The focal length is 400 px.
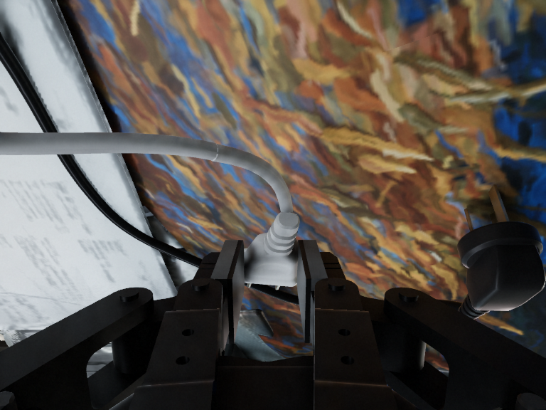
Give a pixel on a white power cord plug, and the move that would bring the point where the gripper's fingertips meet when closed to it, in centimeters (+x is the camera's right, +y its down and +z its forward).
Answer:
(271, 260), offset (0.0, -0.4, -0.6)

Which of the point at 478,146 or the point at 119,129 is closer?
the point at 478,146

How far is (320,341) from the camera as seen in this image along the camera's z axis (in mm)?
79

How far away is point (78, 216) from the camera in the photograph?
0.241m

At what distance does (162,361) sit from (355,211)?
151 millimetres

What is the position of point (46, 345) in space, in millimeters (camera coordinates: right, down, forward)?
(-49, 30, 86)

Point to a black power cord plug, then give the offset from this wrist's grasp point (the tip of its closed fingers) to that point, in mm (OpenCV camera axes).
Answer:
[484, 250], offset (90, -5, 17)

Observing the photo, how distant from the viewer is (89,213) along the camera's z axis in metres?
0.237

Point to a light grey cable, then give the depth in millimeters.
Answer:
[62, 144], 74 millimeters

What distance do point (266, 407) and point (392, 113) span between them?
5.08 inches

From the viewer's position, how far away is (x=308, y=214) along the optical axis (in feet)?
0.706

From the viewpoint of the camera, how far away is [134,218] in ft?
0.764

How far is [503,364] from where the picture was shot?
0.079 m

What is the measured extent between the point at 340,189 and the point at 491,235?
0.225ft

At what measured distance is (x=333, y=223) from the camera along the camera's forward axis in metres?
0.217

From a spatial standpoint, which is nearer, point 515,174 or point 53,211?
point 515,174

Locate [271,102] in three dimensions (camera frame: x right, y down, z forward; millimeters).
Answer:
(0, -44, 170)

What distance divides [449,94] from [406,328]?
0.098 m

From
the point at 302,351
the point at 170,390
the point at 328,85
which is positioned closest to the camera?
the point at 170,390

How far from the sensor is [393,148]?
6.92 inches
